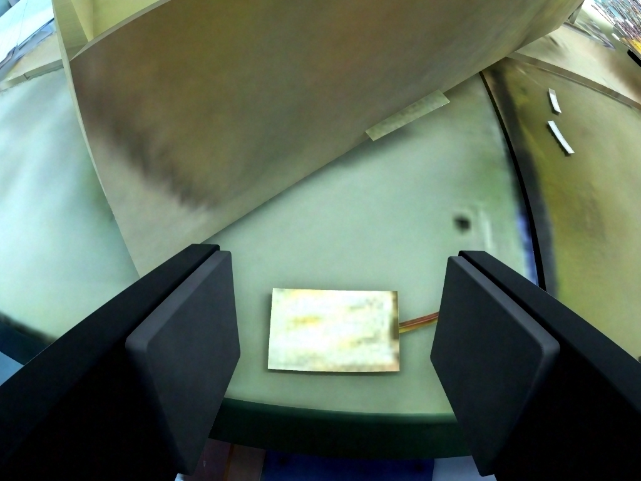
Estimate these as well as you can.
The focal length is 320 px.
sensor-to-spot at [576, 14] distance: 6.0 inches.
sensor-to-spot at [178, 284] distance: 1.8 inches.
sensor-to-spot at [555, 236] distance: 3.8 inches.
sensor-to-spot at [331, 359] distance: 3.2 inches.
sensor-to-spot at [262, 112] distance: 2.4 inches.
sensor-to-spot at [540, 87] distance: 5.2 inches.
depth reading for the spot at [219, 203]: 3.3 inches.
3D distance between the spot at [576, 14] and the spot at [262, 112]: 11.3 inches.
